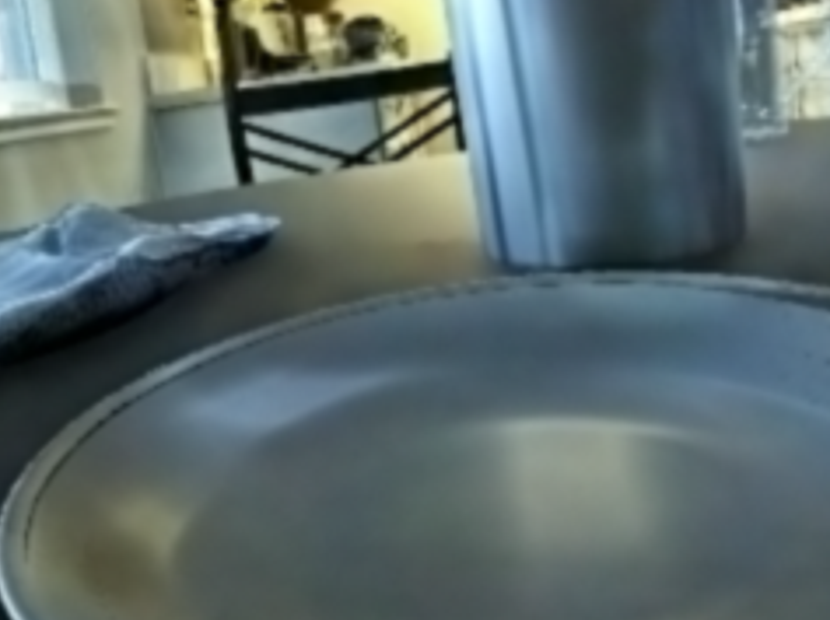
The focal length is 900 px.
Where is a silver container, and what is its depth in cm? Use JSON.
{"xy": [583, 85], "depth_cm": 37.9}
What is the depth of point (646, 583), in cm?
15.2
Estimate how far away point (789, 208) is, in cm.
47.0
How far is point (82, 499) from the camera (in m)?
0.18
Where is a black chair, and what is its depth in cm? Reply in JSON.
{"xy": [253, 103], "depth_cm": 148.2}
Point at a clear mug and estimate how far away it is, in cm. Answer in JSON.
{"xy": [758, 106], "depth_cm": 78.4}
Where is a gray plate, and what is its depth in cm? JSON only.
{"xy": [705, 558], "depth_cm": 15.7}
